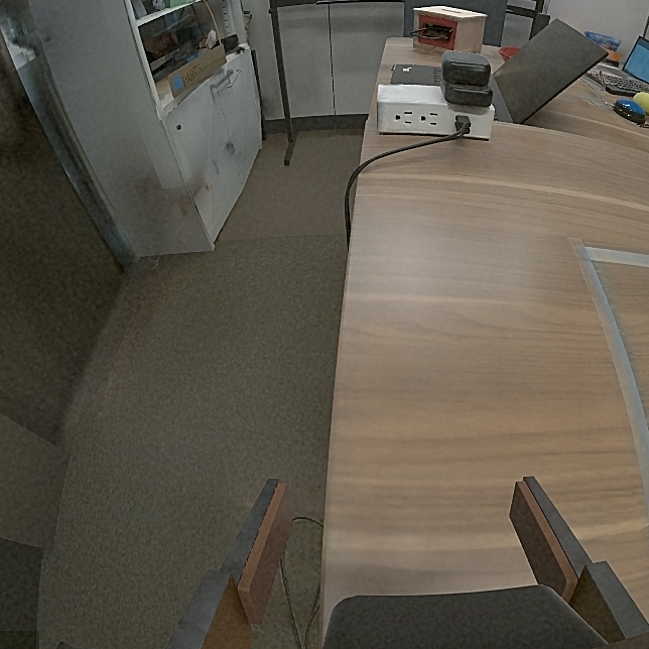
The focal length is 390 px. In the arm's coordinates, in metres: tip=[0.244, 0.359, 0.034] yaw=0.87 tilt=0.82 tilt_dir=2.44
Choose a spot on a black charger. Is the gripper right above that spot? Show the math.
Black charger: at (472, 70)
Spot straight below the gripper: (393, 532)
Offset right in the picture ≈ 0.094 m
Offset up in the picture ≈ 0.433 m
Picture right, in the arm's axes = (cos(yaw), sin(yaw)) = (cos(0.87), sin(0.87)) = (0.645, 0.764)
Picture up, in the arm's axes = (-sin(yaw), cos(yaw)) = (-0.764, 0.645)
Move = offset right × picture right + offset up × picture up = 0.094 × (0.645, 0.764) + 0.433 × (-0.764, 0.645) = (-0.270, 0.351) m
Goal = tip + move = (0.244, 0.359) + (-0.270, 0.351) = (-0.026, 0.710) m
Distance to move = √((-0.270)² + 0.351²) = 0.443 m
Lined up (within 0.02 m)? 0.443 ≥ 0.02, so no
